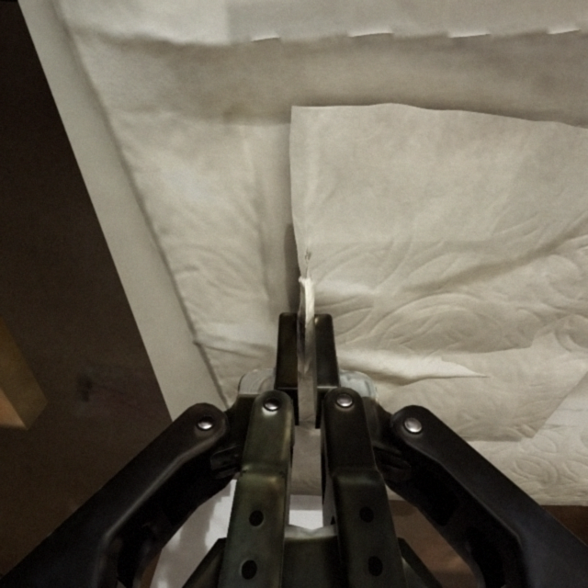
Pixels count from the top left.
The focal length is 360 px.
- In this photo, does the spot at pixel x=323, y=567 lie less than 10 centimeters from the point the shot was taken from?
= yes
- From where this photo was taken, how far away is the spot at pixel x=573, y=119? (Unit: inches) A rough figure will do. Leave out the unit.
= 4
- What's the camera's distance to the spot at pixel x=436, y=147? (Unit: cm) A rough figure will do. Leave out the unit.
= 11
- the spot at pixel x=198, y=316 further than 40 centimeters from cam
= no
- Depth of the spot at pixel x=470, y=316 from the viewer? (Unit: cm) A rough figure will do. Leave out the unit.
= 15
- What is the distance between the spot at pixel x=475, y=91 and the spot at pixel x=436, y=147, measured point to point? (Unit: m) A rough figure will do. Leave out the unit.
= 0.02
